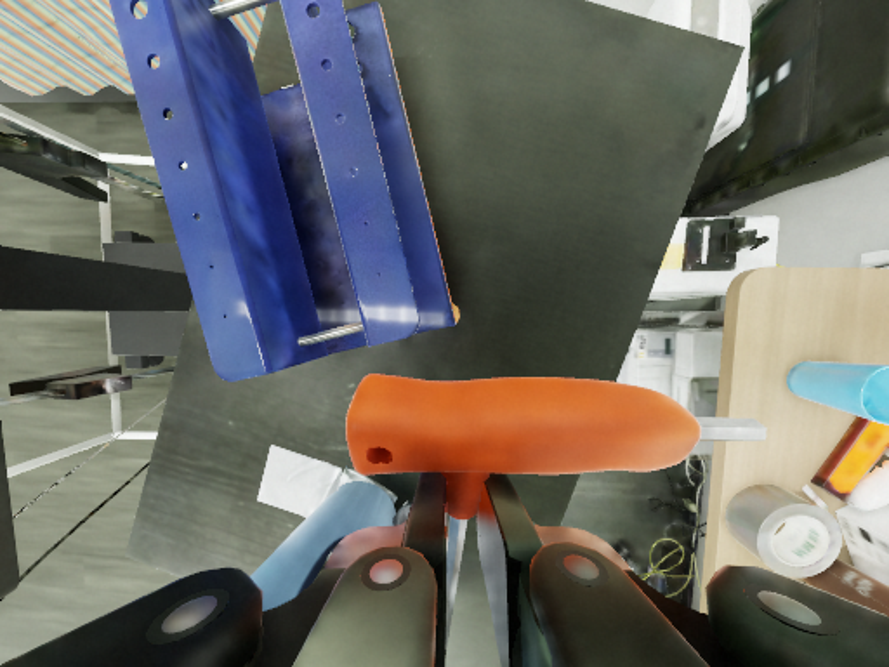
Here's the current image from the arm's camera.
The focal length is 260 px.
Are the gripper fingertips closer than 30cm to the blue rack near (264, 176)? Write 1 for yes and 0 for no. 1
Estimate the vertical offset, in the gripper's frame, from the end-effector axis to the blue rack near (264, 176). up by 13.9cm
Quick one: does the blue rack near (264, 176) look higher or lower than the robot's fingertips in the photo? higher
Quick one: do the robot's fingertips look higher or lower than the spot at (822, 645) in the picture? higher
